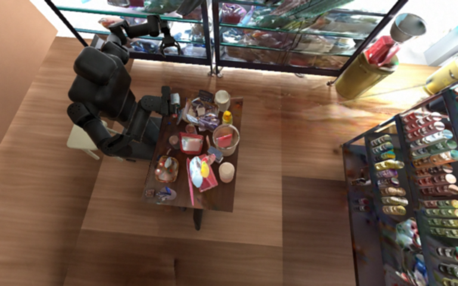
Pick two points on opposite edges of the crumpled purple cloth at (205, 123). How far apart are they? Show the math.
Actual size ≈ 15.1 cm
Edge pixels: (198, 126), (218, 118)
Apparent size = sqrt((218 - 198)^2 + (126 - 118)^2) = 22 px
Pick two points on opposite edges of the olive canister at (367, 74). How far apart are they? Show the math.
Actual size ≈ 37.0 cm
Edge pixels: (356, 58), (375, 84)
Apparent size = sqrt((375 - 356)^2 + (84 - 58)^2) = 32 px
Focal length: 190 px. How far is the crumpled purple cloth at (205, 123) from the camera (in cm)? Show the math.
Distance = focal length * actual size / apparent size = 190 * 15.1 / 22 = 130.4 cm
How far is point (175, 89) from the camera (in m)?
1.541
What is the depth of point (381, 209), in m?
1.565
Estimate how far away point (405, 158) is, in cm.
137.8
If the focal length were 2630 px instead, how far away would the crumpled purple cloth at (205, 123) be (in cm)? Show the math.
Distance = focal length * actual size / apparent size = 2630 * 15.1 / 22 = 1805.1 cm
